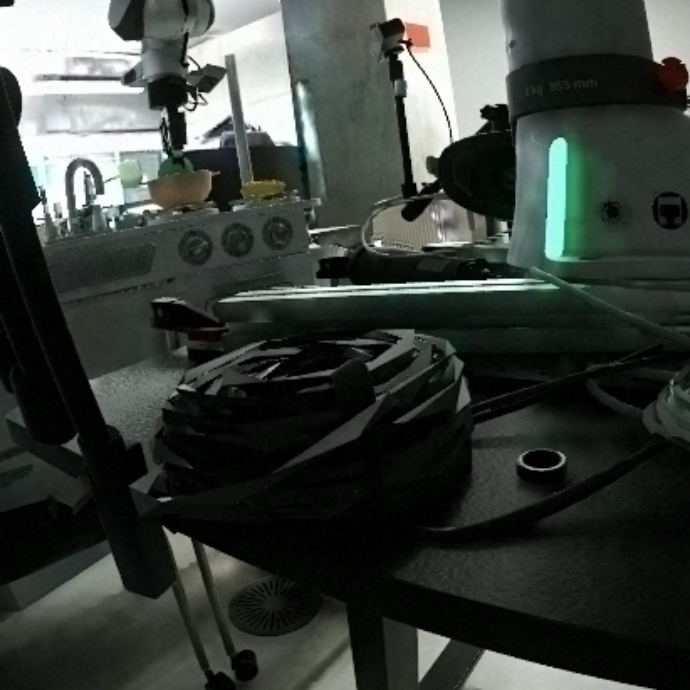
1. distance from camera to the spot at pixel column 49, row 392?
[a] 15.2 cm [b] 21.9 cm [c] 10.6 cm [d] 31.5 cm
b
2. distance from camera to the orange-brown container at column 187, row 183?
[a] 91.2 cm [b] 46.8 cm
a
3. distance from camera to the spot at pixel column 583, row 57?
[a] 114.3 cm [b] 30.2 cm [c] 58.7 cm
b
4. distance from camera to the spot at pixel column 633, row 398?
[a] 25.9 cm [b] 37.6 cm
a
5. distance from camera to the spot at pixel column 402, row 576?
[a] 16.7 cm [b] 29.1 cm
a
